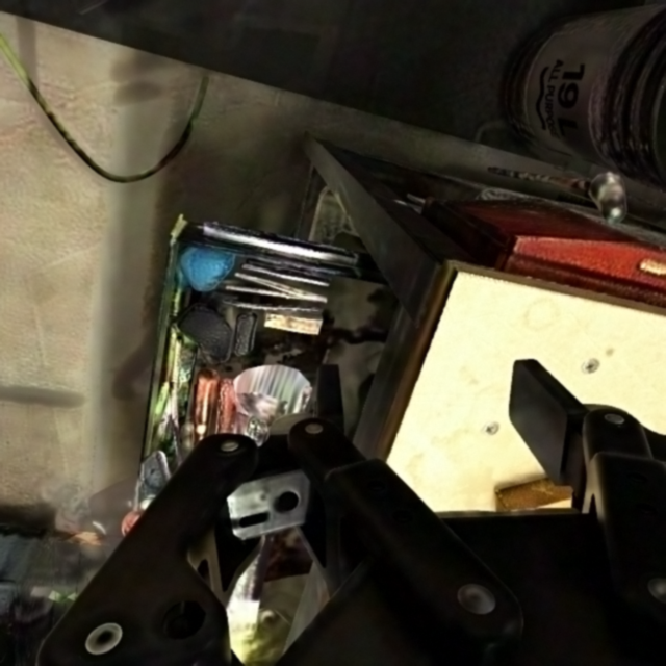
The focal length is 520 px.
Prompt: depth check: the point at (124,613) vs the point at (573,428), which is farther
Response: The point at (573,428)

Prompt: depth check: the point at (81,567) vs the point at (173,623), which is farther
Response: The point at (81,567)

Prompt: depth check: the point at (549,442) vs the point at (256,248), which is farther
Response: The point at (256,248)

